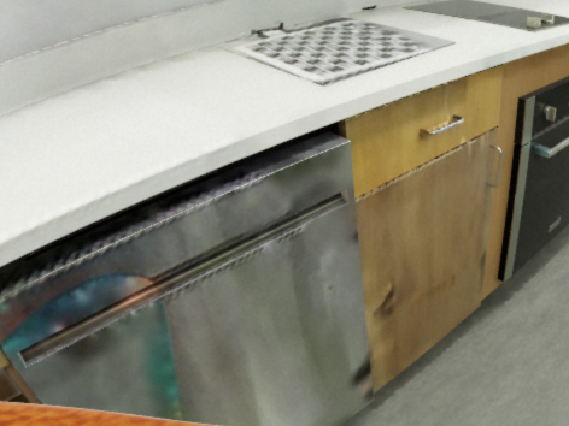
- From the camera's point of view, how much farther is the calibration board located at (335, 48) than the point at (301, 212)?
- 0.226 m
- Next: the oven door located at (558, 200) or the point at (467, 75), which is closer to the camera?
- the point at (467, 75)
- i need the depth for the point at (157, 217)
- 0.633 m
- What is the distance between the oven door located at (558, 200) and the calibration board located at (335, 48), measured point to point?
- 0.904 m
